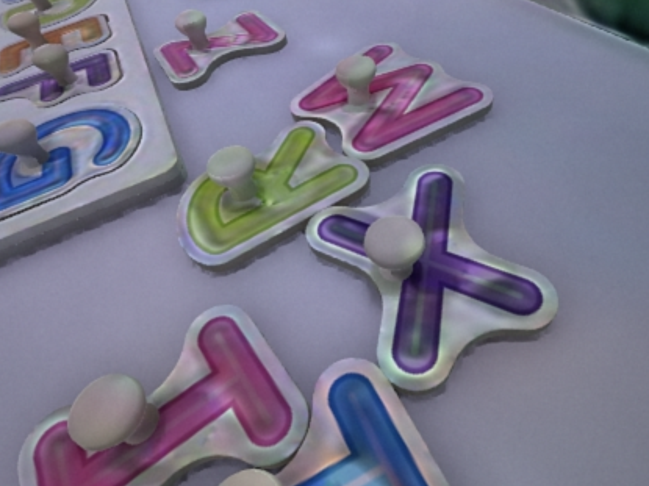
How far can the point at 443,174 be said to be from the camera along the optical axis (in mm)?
90

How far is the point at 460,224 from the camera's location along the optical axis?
0.081 metres

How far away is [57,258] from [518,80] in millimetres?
133

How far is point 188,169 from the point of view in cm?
11.4

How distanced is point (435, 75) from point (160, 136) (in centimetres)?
8.0

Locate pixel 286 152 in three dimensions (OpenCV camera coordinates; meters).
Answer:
(-0.009, -0.024, 0.105)

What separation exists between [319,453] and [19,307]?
79 mm

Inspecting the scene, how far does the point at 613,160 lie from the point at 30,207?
0.143 m

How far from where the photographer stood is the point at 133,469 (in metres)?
0.065

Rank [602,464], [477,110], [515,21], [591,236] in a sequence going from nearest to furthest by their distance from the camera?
[602,464] < [591,236] < [477,110] < [515,21]

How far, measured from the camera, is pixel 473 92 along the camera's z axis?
10.6cm

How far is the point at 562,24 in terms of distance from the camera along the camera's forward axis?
0.125 metres

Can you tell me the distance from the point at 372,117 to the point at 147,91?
74 millimetres

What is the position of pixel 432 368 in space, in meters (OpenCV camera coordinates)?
(0.018, 0.021, 0.064)

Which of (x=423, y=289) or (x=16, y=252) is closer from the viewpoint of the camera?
(x=423, y=289)

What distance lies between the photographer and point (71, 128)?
125 millimetres

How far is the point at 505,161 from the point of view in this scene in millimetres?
94

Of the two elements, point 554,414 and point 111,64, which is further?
point 111,64

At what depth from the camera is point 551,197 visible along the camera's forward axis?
8.5cm

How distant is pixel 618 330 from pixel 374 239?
1.81 inches

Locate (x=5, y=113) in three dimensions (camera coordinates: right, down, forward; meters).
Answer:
(-0.103, -0.042, 0.138)

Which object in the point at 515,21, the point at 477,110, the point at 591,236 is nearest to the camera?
the point at 591,236
